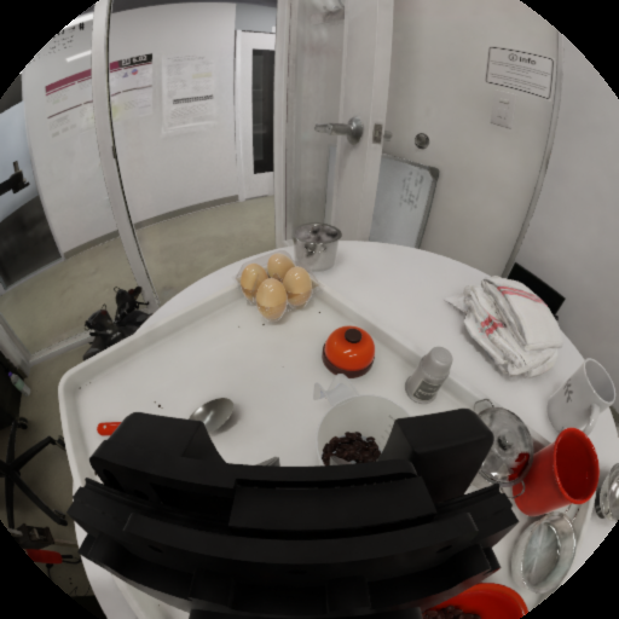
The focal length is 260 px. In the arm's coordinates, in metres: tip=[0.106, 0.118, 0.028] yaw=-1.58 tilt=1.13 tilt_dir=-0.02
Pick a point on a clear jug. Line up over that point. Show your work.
Clear jug: at (346, 410)
Spot straight below the gripper: (303, 488)
Offset right in the image ≈ 0.037 m
Offset up in the image ≈ 0.059 m
Image right, in the arm's axes = (cos(yaw), sin(yaw)) = (cos(-1.58), sin(-1.58)) = (-0.009, -1.000)
Image up, in the arm's axes = (-sin(yaw), cos(yaw)) = (1.000, -0.009)
Move = offset right × image right + offset up × image up = 0.037 × (-0.009, -1.000) + 0.059 × (1.000, -0.009) = (0.059, -0.038) m
New position = tip + move = (0.106, 0.118) + (0.059, -0.038) = (0.165, 0.080) m
Length of the move = √(0.059² + (-0.038)²) = 0.070 m
Lined up before moving (within 0.02 m)? 0.070 ≥ 0.02, so no
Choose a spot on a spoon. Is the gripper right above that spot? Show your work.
Spoon: at (213, 412)
Spot straight below the gripper: (303, 488)
Offset right in the image ≈ -0.103 m
Offset up in the image ≈ 0.080 m
Image right, in the arm's axes = (cos(yaw), sin(yaw)) = (cos(-1.58), sin(-1.58)) = (-0.009, -1.000)
Image up, in the arm's axes = (-sin(yaw), cos(yaw)) = (1.000, -0.009)
Move = offset right × image right + offset up × image up = -0.103 × (-0.009, -1.000) + 0.080 × (1.000, -0.009) = (0.081, 0.102) m
New position = tip + move = (0.106, 0.118) + (0.081, 0.102) = (0.187, 0.220) m
Length of the move = √(0.081² + 0.102²) = 0.130 m
Lined up (within 0.02 m)? 0.130 ≥ 0.02, so no
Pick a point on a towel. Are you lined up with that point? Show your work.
Towel: at (527, 306)
Spot straight below the gripper: (303, 488)
Offset right in the image ≈ 0.361 m
Offset up in the image ≈ 0.189 m
Image right, in the arm's axes = (cos(yaw), sin(yaw)) = (cos(-1.58), sin(-1.58)) = (-0.009, -1.000)
Image up, in the arm's axes = (-sin(yaw), cos(yaw)) = (1.000, -0.009)
Move = offset right × image right + offset up × image up = 0.361 × (-0.009, -1.000) + 0.189 × (1.000, -0.009) = (0.186, -0.363) m
New position = tip + move = (0.106, 0.118) + (0.186, -0.363) = (0.292, -0.245) m
Length of the move = √(0.186² + (-0.363)²) = 0.408 m
Lined up (within 0.02 m)? 0.408 ≥ 0.02, so no
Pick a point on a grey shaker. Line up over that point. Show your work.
Grey shaker: at (429, 379)
Spot straight below the gripper: (303, 488)
Offset right in the image ≈ 0.139 m
Offset up in the image ≈ 0.097 m
Image right, in the arm's axes = (cos(yaw), sin(yaw)) = (cos(-1.58), sin(-1.58)) = (-0.009, -1.000)
Image up, in the arm's axes = (-sin(yaw), cos(yaw)) = (1.000, -0.009)
Move = offset right × image right + offset up × image up = 0.139 × (-0.009, -1.000) + 0.097 × (1.000, -0.009) = (0.096, -0.140) m
New position = tip + move = (0.106, 0.118) + (0.096, -0.140) = (0.202, -0.022) m
Length of the move = √(0.096² + (-0.140)²) = 0.170 m
Lined up before moving (within 0.02 m)? 0.170 ≥ 0.02, so no
